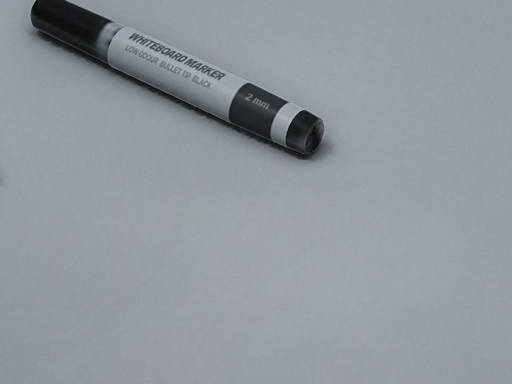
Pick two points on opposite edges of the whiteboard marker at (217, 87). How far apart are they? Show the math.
Real size ≈ 1.8 cm
Opposite edges: (206, 111), (225, 71)
Apparent size = √((225 - 206)² + (111 - 71)²) = 44 px
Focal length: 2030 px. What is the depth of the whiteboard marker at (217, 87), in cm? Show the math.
Depth = focal length · real size / apparent size = 2030 · 1.8 / 44 = 83.0 cm
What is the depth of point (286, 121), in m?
0.810
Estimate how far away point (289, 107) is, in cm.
81.4
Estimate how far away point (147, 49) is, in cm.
84.5
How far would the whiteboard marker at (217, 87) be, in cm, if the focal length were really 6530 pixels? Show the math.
Depth = focal length · real size / apparent size = 6530 · 1.8 / 44 = 267.1 cm
